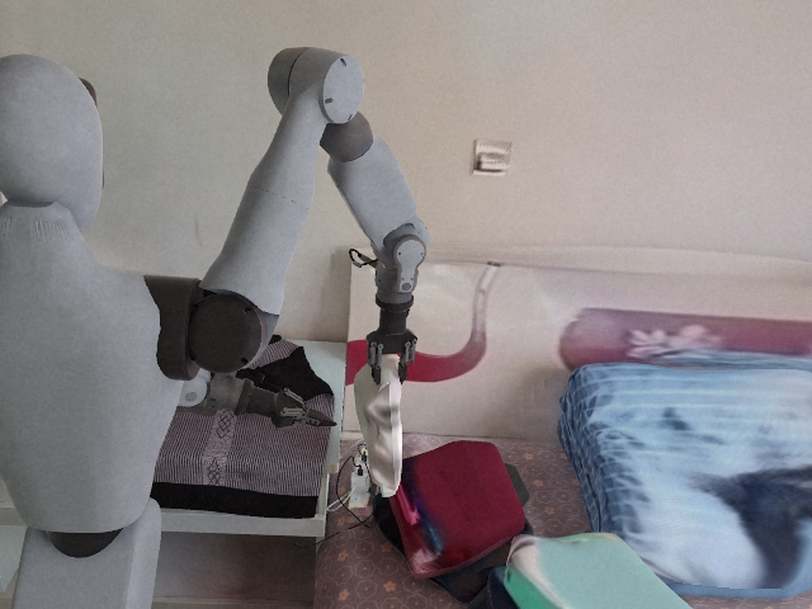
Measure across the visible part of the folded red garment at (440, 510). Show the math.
Physical span ≈ 26.5 cm
Edge pixels: (398, 525), (512, 486)
Apparent span = √((512 - 398)² + (525 - 486)²) = 120 px
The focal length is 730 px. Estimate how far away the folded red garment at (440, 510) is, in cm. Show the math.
Depth = focal length · physical span / apparent span = 730 · 26.5 / 120 = 161.2 cm
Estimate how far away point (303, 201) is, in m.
0.947
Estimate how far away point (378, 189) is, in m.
1.100
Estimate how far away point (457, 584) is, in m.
1.469
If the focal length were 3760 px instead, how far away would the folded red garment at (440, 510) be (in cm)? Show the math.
Depth = focal length · physical span / apparent span = 3760 · 26.5 / 120 = 830.3 cm
